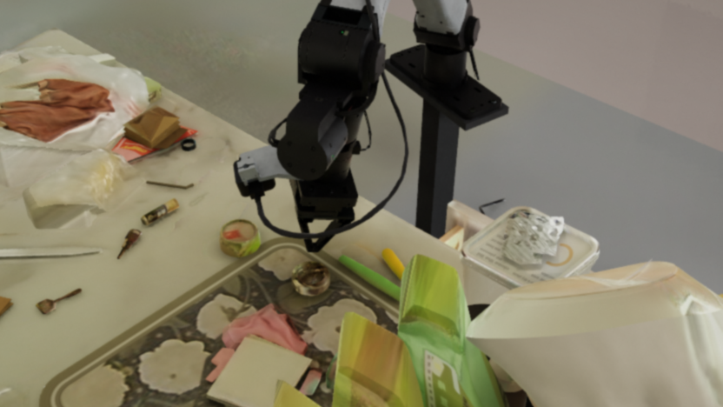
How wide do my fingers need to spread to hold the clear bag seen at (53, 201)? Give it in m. 0.08
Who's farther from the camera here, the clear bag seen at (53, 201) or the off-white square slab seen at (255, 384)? clear bag
